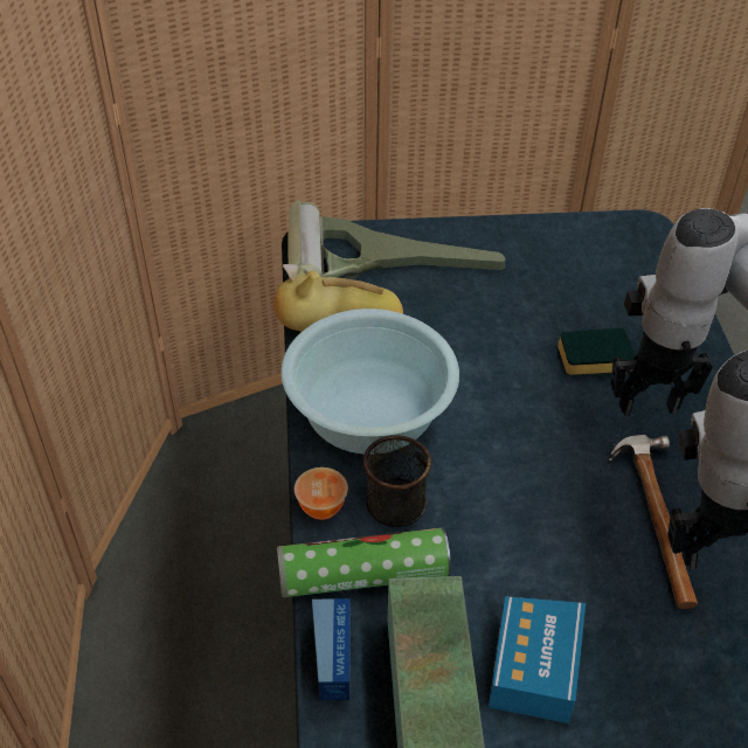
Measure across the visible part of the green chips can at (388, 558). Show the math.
Actual size ≈ 22.1 cm
Endpoints: (285, 571), (449, 551)
Size in pixels = sqrt((449 - 285)^2 + (571 - 551)^2) = 165 px
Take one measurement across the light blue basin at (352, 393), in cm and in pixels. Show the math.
Actual size ≈ 25.1 cm
Endpoints: (316, 321), (425, 430)
Size in pixels = sqrt((425 - 316)^2 + (430 - 321)^2) = 154 px
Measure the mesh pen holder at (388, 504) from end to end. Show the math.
Actual size ≈ 13.5 cm
Endpoints: (396, 434), (396, 527)
Size in pixels = 527 - 434 = 93 px
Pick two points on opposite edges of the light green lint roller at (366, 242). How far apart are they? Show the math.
Actual size ≈ 38.6 cm
Endpoints: (288, 237), (500, 253)
Size in pixels = sqrt((500 - 288)^2 + (253 - 237)^2) = 213 px
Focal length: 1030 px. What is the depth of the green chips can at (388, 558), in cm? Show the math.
Depth = focal length * actual size / size in pixels = 1030 * 22.1 / 165 = 138.0 cm
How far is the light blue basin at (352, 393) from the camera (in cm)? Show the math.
Depth = focal length * actual size / size in pixels = 1030 * 25.1 / 154 = 167.9 cm
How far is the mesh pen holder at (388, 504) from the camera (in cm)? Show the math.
Depth = focal length * actual size / size in pixels = 1030 * 13.5 / 93 = 149.5 cm
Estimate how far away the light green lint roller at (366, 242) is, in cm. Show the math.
Depth = focal length * actual size / size in pixels = 1030 * 38.6 / 213 = 186.7 cm
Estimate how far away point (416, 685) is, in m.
1.223
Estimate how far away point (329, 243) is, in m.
1.942
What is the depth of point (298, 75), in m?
2.073
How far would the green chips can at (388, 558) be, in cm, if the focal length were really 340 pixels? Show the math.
Depth = focal length * actual size / size in pixels = 340 * 22.1 / 165 = 45.5 cm
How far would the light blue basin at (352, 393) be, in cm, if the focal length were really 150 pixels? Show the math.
Depth = focal length * actual size / size in pixels = 150 * 25.1 / 154 = 24.4 cm
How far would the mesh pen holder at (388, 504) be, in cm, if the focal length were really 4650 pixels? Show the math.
Depth = focal length * actual size / size in pixels = 4650 * 13.5 / 93 = 675.0 cm
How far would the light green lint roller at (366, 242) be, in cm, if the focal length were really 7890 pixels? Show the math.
Depth = focal length * actual size / size in pixels = 7890 * 38.6 / 213 = 1429.8 cm
